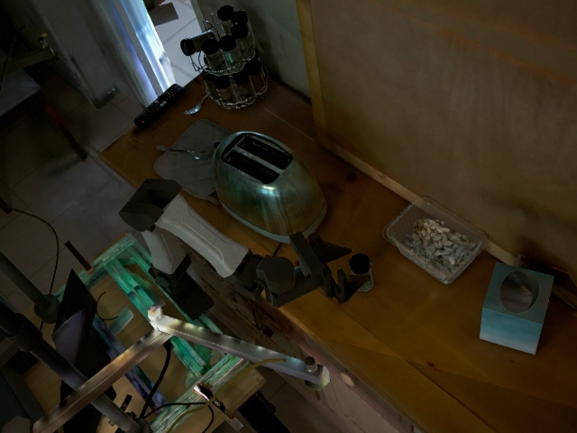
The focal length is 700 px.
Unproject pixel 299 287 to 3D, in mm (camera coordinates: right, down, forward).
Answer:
(22, 138, 1375)

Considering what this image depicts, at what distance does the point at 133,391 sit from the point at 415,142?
34.05 inches

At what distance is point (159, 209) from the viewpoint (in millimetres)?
1330

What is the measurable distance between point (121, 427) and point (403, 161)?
0.832 metres

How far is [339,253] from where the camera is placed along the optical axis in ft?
4.835

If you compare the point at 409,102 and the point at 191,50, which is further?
the point at 191,50

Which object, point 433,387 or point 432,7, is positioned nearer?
point 432,7

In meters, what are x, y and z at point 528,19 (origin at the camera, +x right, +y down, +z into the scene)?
(0.358, -0.294, 1.049)

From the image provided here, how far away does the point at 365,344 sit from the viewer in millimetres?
1470

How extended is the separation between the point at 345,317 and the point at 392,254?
0.186 m

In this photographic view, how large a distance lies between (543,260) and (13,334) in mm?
992

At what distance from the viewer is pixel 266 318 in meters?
1.913

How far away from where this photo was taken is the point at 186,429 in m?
1.578

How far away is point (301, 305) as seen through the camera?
5.087 ft

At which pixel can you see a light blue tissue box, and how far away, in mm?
(517, 309), 1452 mm

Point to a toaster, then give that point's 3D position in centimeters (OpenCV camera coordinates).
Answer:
(269, 179), at (-4.4, -8.4, 161.4)

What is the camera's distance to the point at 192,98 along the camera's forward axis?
199.9cm

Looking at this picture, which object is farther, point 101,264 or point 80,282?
point 101,264

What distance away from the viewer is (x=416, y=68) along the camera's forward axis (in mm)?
1319

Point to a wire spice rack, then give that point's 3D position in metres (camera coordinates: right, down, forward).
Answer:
(239, 105), at (-0.136, -0.307, 1.941)
